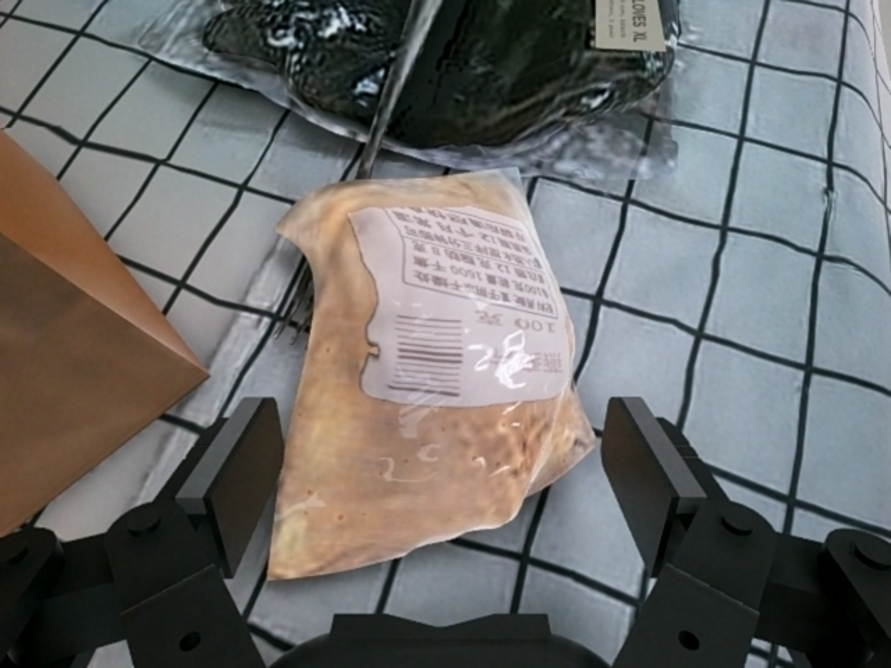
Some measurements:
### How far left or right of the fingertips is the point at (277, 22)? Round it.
Left 7 centimetres.

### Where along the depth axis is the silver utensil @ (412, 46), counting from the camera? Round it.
19 centimetres.

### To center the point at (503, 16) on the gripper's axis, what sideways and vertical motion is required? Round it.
Right 2 centimetres, up 11 centimetres.

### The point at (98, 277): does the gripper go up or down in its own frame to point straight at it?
Up.

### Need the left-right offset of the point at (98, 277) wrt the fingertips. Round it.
Left 12 centimetres.

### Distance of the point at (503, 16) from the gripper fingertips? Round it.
17 centimetres.

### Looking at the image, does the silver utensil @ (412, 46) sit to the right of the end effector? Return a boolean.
False

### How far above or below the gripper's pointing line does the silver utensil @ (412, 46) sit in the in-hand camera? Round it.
Up 10 centimetres.

